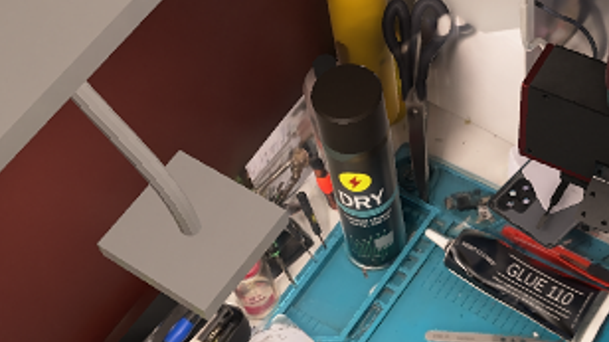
**Give me the range from the camera to pixel 352,333. (in mm) Use a full sentence.**
The camera's distance to pixel 352,333 comes out to 1071 millimetres.

**How distant is pixel 418,196 from pixel 364,317? (in mm) Use a full sentence.**
The segment joining pixel 364,317 and pixel 418,196 has a length of 127 millimetres.

**So which is further, pixel 82,26 or pixel 406,335? Use a full sentence.**
For pixel 82,26 versus pixel 406,335, the deeper object is pixel 406,335.

**What's the depth of pixel 497,311 in this frame? (in mm) Use a full sentence.**
Judging by eye, pixel 497,311 is 1064 millimetres from the camera.

